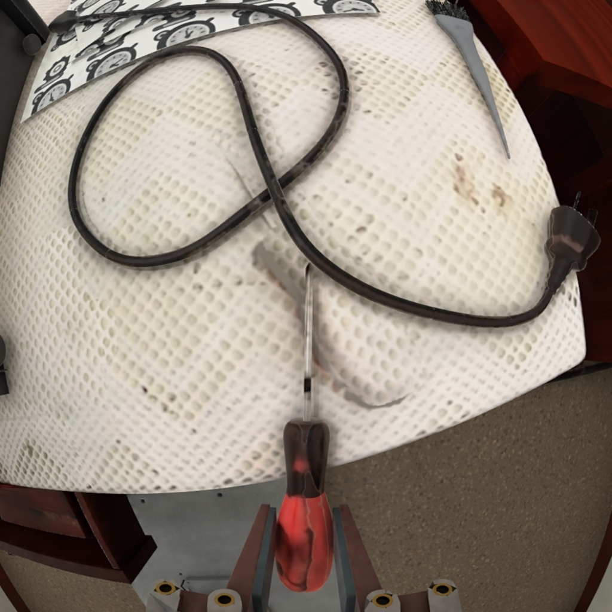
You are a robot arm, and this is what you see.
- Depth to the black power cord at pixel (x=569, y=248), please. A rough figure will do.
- ~5 inches
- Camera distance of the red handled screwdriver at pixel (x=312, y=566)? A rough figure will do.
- ~4 inches
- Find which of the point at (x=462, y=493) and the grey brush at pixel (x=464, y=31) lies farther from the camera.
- the point at (x=462, y=493)
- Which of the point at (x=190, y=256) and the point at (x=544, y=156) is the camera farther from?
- the point at (x=544, y=156)
